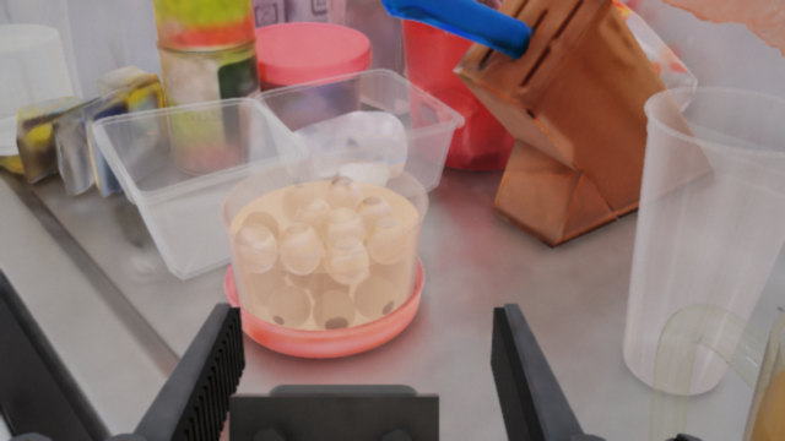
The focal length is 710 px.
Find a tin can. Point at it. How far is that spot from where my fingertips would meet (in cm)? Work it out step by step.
Where the fingertips would meet: pixel (368, 315), depth ~ 22.6 cm
Tin can: pixel (236, 72), depth ~ 59.9 cm
Forward = object depth - fingertip depth = 59.9 - 22.6 = 37.3 cm
Right of the fingertips ~ -12.4 cm
Down from the fingertips ~ -15.5 cm
Distance = sqrt(forward**2 + right**2 + down**2) = sqrt(37.3**2 + (-12.4)**2 + (-15.5)**2) = 42.3 cm
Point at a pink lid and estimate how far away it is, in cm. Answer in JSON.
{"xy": [342, 346], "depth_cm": 42.8}
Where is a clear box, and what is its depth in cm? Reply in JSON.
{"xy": [201, 156], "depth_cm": 60.0}
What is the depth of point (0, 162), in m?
0.655
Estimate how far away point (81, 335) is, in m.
0.430
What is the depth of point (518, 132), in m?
0.541
